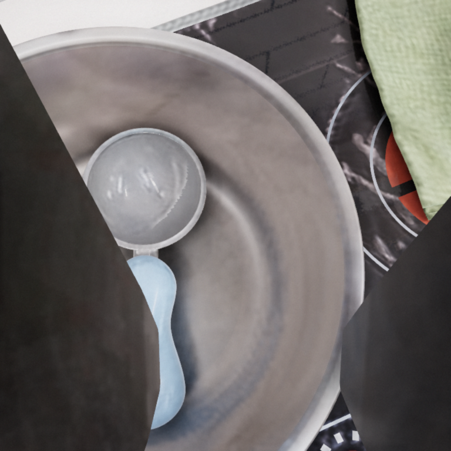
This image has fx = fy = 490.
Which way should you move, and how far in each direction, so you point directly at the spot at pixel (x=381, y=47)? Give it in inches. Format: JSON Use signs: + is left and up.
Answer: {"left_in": -1.9, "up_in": 2.5}
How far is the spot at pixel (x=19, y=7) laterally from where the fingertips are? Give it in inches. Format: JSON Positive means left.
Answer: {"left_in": 3.3}
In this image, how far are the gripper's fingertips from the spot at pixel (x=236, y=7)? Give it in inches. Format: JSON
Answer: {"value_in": 5.4}
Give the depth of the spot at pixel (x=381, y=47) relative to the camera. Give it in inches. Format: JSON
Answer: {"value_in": 6.5}
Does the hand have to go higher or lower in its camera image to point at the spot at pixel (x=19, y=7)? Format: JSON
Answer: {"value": "up"}
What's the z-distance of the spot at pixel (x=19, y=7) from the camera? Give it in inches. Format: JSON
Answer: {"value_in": 7.4}
